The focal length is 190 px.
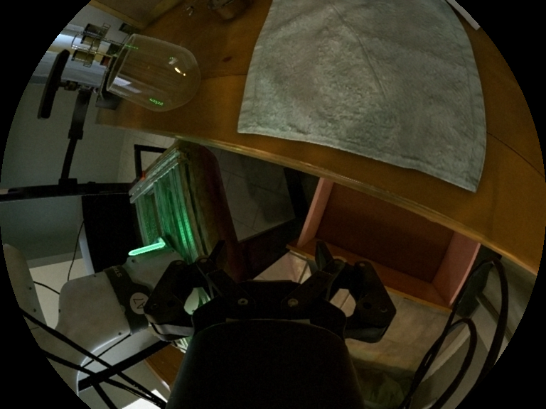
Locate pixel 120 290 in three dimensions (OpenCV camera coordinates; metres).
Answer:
(-0.217, 0.123, 0.186)

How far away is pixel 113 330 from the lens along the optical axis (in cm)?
15.4

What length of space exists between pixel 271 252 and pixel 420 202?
464 millimetres

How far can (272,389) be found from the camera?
1.20 inches

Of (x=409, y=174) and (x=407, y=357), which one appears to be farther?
(x=407, y=357)

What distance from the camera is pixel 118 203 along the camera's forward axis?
1.522 ft

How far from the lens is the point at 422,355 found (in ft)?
2.277

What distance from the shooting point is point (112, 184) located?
398 mm

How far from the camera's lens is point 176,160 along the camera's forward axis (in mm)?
313

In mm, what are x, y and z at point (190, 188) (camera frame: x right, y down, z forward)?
(-158, -31, 336)

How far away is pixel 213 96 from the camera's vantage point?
0.188m

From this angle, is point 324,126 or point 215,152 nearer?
point 324,126

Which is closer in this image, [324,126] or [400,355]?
[324,126]

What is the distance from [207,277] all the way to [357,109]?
161mm

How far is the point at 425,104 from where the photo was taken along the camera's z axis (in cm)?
9.4

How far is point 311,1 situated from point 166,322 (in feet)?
1.035

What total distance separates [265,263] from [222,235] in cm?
17.1
